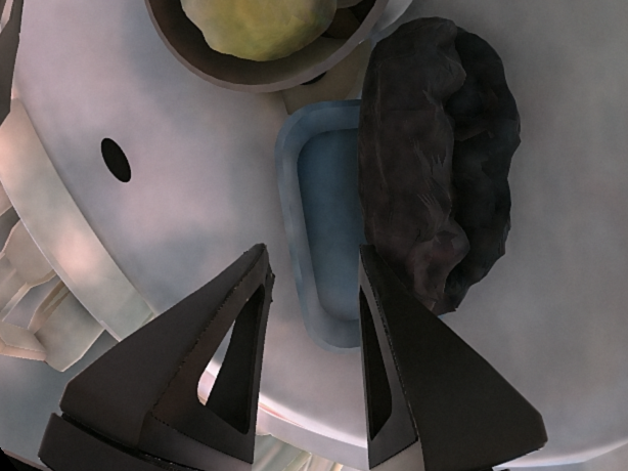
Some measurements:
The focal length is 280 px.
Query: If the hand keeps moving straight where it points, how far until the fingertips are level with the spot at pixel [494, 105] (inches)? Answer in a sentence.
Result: In the pointing direction, the distance still to close between the jaws and the spot at pixel [494, 105] is 0.3in.
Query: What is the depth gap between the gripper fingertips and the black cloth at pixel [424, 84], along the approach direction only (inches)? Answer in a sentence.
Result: Counting only the direction the gripper points, the black cloth is ahead of the jaw tips by 0.2in.
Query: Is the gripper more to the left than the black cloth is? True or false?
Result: True
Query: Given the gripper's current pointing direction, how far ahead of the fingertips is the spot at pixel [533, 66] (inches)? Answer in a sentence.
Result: Along the gripper's pointing direction, the spot at pixel [533, 66] lies ahead of the fingertips by 1.5in.
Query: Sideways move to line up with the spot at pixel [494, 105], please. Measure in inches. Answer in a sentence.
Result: The left/right gap between the gripper fingers and the spot at pixel [494, 105] measures 2.2in to the right.
